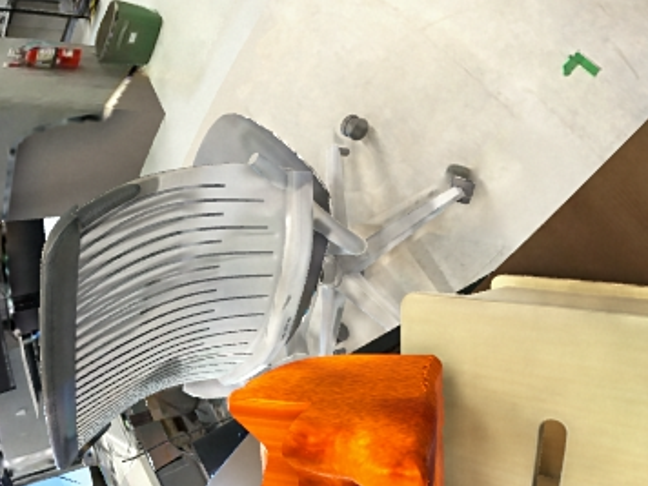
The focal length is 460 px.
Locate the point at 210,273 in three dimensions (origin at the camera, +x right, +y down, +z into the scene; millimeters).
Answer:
(-153, 39, 611)

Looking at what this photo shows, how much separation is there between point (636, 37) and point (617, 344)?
954mm

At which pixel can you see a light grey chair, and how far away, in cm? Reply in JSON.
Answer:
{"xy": [235, 237], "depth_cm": 62.2}

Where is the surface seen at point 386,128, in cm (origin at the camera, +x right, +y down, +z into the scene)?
(16.3, -31.3, 122.6)

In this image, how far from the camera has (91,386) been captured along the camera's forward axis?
1.664 feet

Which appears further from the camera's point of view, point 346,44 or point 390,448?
point 346,44

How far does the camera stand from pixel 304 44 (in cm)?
145.4

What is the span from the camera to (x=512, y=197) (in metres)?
0.98

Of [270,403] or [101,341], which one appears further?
[101,341]

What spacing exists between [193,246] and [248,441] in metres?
0.34

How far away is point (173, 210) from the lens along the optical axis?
1.773 feet

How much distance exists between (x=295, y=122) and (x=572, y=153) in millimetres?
883

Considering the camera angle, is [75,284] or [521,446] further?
[75,284]

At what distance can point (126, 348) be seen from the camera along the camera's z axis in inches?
21.13

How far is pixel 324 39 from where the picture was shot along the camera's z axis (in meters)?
1.39

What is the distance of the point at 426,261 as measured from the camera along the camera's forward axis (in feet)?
3.75

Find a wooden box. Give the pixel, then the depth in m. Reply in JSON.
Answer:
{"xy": [590, 430], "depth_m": 0.145}

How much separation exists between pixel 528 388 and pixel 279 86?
4.989 feet

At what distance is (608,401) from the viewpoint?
140 mm
